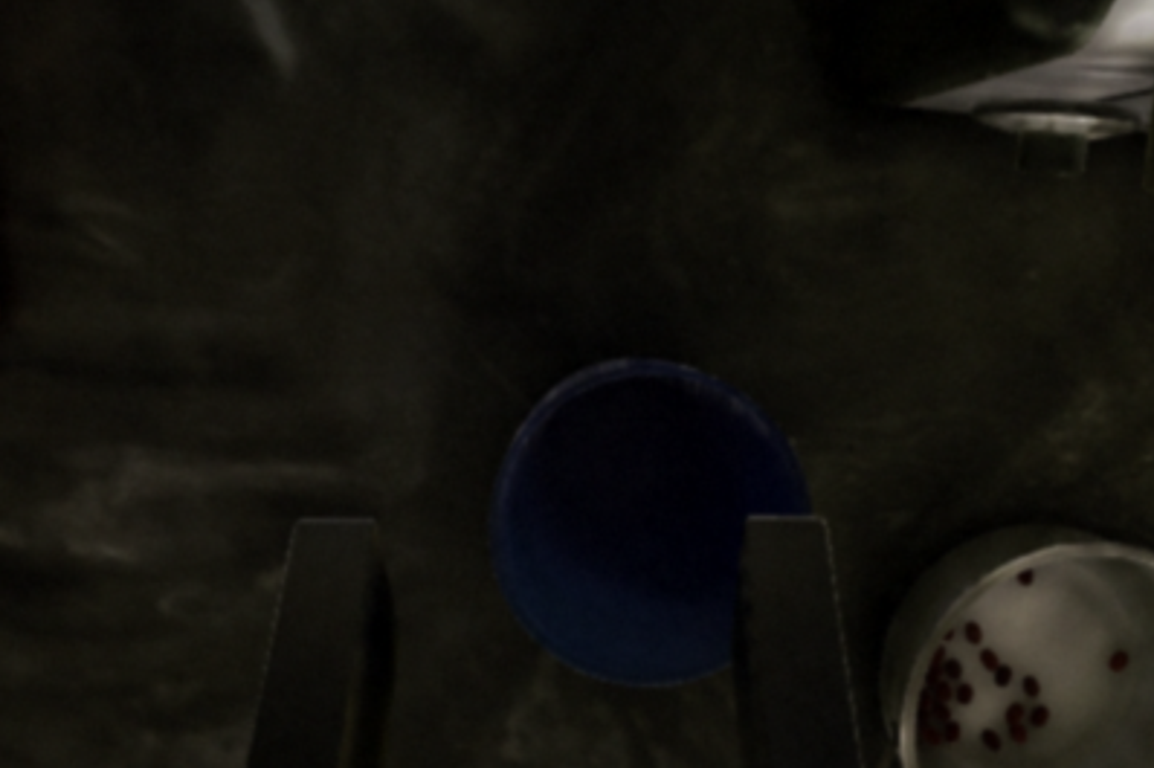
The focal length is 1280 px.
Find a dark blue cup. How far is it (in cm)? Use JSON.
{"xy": [642, 581], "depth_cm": 40.8}
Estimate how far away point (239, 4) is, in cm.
43.7
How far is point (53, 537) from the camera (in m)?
0.447
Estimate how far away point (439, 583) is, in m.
0.455
